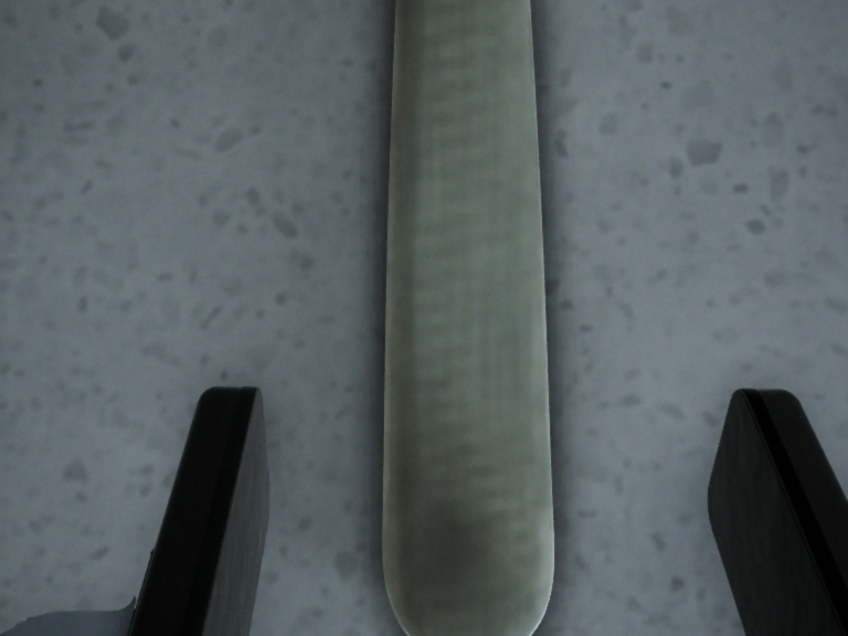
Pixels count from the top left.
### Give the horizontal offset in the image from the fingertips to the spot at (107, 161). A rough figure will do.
Relative to the jaws, the side-to-side position of the spot at (107, 161) is 6 cm to the left.

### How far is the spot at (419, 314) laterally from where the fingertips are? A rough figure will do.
The lateral shift required before the jaws line up with the spot at (419, 314) is 1 cm to the left.

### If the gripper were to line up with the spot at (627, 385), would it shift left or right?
To grasp the spot at (627, 385), the jaws have to slide right.

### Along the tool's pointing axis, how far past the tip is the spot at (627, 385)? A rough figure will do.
Along the tool axis, the spot at (627, 385) sits beyond the tool tip by 3 cm.

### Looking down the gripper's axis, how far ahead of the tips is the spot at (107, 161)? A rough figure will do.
Moving straight along its axis, the tool tip reaches the level of the spot at (107, 161) after 5 cm.

